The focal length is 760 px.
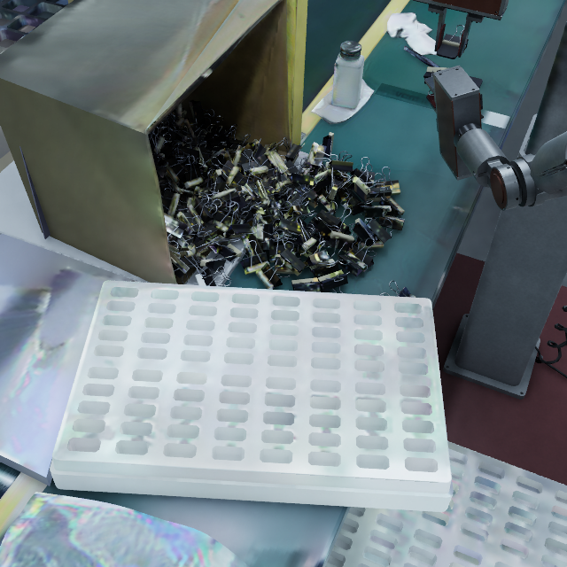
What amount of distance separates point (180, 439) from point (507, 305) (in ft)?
2.567

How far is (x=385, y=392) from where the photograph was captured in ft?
3.275

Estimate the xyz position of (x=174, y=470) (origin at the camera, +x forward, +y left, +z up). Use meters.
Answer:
(0.920, 0.132, -0.226)

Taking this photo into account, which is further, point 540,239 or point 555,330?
point 555,330

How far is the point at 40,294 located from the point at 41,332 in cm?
7.7

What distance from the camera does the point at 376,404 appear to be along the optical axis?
99.6 centimetres

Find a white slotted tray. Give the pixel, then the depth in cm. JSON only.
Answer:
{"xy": [331, 396], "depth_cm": 99.1}

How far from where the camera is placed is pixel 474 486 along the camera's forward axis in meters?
1.149

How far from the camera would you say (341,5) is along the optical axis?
1.876 metres

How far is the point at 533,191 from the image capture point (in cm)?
103.5

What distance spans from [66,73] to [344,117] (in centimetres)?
65.6

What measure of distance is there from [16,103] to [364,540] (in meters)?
0.774

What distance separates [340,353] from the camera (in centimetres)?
104.0

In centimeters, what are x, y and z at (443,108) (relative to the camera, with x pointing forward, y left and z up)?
(117.4, -24.6, 26.9)

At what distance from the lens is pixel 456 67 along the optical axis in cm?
117.1

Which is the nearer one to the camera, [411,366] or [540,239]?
[411,366]

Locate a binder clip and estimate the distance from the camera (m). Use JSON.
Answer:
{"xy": [360, 229], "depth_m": 1.230}

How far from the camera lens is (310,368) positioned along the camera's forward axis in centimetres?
102.2

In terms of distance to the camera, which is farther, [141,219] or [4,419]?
[141,219]
